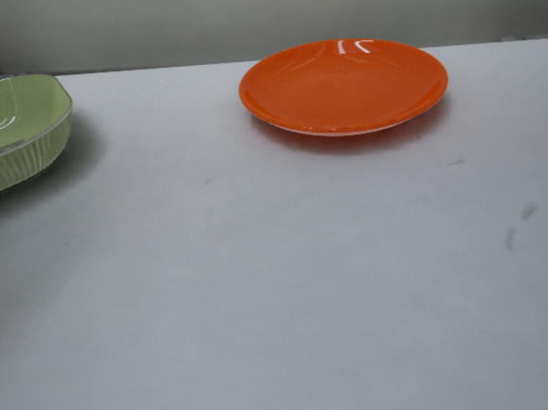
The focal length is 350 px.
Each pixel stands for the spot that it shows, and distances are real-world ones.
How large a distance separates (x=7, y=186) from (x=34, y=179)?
19 mm

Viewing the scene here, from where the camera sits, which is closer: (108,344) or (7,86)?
(108,344)

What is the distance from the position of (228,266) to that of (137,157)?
12.7 cm

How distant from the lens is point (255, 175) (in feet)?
0.73

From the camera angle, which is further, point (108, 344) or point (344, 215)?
point (344, 215)

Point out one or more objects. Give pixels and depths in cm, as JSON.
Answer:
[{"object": "green square dish", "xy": [22, 130], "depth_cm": 29.6}, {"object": "orange round plate", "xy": [285, 90], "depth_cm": 28.8}]

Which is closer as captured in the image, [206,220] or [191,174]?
[206,220]

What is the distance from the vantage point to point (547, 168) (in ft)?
0.65

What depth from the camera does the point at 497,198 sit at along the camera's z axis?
0.608 ft

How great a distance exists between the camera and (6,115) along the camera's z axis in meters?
0.30

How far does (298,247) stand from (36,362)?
0.12 m

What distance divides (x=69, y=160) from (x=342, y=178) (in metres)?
0.20

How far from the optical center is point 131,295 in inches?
6.60

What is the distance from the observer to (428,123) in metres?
0.24

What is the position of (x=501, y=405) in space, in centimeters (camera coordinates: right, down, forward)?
(7.4, 6.5, 12.1)

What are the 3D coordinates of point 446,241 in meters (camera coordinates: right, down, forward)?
(0.081, 0.017, 0.170)

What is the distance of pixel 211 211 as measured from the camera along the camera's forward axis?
0.20m

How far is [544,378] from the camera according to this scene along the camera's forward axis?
126 millimetres
